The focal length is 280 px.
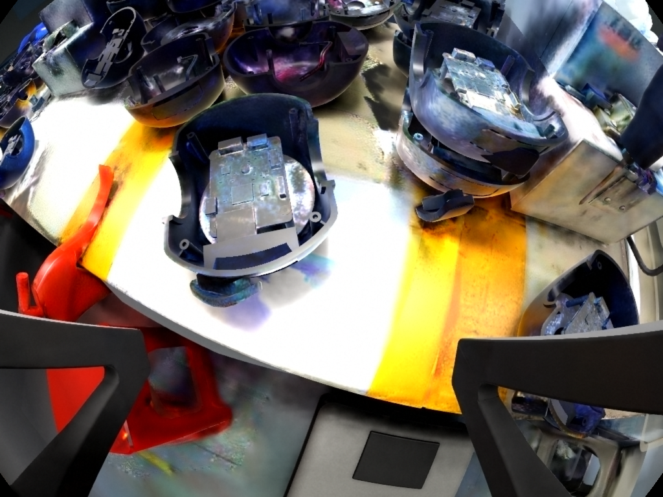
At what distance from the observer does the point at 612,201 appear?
107mm

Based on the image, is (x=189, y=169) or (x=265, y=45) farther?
(x=265, y=45)

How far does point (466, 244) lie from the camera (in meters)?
0.151

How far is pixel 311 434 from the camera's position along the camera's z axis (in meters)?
0.602

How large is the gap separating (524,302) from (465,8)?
0.237m

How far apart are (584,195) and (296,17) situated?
31.6 centimetres

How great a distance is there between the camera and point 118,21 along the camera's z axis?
177 mm

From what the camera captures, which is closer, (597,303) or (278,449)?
(597,303)

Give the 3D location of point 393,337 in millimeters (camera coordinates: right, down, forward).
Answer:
(32, 45, 133)

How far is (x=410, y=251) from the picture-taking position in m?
0.149

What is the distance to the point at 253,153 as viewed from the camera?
133mm

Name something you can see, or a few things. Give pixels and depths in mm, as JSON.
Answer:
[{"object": "dark housing", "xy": [291, 67], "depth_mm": 202}, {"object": "black cable", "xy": [642, 266], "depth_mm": 111}]

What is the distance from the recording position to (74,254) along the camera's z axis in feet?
0.433

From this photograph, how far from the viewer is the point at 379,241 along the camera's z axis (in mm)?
151

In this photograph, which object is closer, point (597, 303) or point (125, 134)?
point (597, 303)

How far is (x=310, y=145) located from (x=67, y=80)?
39.0 cm

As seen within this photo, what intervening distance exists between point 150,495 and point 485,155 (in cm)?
135.6

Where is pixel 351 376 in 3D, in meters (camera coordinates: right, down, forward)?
(0.010, 0.064, 0.126)
